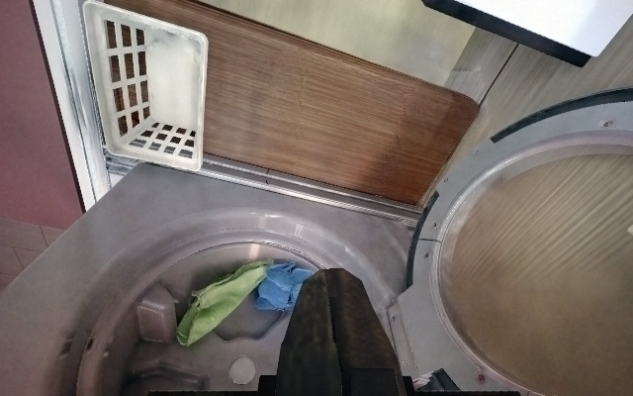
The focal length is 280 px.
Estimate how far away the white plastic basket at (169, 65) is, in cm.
28.8
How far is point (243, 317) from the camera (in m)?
0.35
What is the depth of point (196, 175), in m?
0.35
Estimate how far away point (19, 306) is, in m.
0.19
